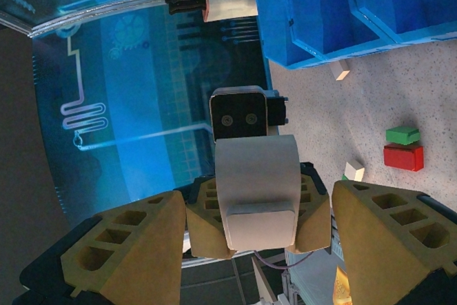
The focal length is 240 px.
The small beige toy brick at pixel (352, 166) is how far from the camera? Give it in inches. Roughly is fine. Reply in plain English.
I'd say 16in.
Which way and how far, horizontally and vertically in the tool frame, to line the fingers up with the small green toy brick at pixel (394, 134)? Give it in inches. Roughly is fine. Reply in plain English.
It's 8in right and 3in down.
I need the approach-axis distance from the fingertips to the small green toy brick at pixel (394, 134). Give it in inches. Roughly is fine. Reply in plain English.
6in in the pointing direction.
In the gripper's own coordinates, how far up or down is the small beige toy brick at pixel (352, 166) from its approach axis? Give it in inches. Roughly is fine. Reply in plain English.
The gripper should go 7in down.
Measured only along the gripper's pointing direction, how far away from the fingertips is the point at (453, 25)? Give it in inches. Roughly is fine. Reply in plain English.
Still 3in.
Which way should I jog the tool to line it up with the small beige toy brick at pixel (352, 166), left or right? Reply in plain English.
Looks like right.
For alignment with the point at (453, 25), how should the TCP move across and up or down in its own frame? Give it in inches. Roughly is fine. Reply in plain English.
7in right and 3in up.
